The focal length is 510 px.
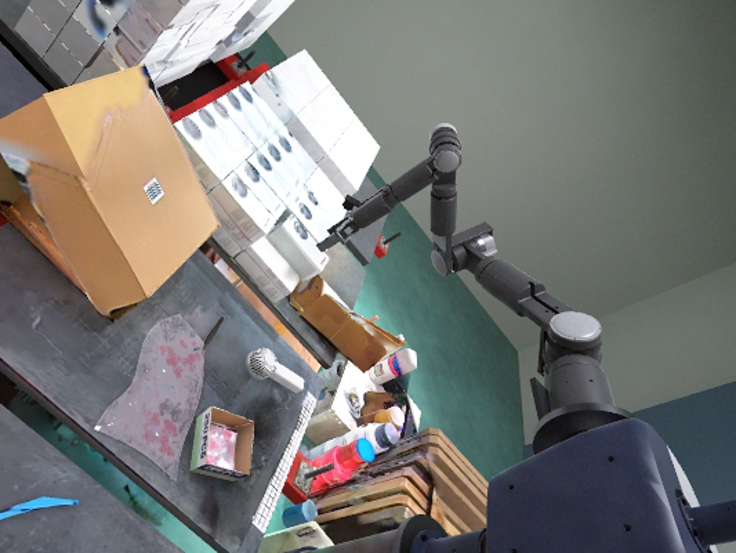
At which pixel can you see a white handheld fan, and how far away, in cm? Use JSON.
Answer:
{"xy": [261, 364], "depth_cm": 102.9}

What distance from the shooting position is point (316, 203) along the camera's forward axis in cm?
131.7

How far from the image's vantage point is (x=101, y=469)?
1513 millimetres

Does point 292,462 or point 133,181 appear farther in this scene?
point 292,462

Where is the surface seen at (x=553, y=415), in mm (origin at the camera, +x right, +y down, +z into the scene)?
(291, 219, 825)

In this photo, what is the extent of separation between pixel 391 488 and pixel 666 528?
131.2 centimetres

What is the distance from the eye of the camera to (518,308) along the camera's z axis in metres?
1.078

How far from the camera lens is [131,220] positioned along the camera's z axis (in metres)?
0.776

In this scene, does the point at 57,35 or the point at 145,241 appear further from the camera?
the point at 57,35

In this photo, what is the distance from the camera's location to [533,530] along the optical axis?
68.7 centimetres

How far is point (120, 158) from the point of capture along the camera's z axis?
0.773 m

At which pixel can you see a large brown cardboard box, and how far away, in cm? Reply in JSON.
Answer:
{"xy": [90, 209], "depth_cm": 71.4}

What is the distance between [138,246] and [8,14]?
0.595m

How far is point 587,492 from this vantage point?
67.8cm

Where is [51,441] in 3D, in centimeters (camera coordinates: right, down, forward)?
(-91.9, 47.9, 143.7)

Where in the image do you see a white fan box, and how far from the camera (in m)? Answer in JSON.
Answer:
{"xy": [249, 208], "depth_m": 1.084}

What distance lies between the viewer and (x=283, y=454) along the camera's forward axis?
100.1cm

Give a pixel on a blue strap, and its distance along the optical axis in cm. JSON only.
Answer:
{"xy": [20, 509], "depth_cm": 61.3}

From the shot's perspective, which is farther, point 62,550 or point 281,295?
point 281,295

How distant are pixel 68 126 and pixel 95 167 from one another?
0.213 feet

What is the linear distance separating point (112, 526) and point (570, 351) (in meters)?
0.816
